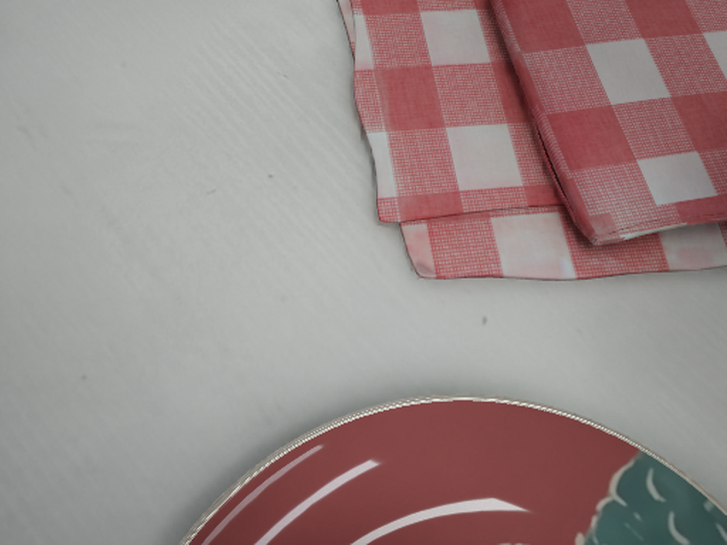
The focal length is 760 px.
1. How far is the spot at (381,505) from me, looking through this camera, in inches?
Close to 9.8 in.
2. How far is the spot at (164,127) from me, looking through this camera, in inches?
Close to 12.6 in.
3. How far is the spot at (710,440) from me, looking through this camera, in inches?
Close to 10.9 in.
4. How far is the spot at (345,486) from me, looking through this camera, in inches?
Close to 9.7 in.
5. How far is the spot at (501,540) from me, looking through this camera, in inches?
Close to 9.8 in.
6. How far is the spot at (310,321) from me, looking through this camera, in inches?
Close to 11.3 in.
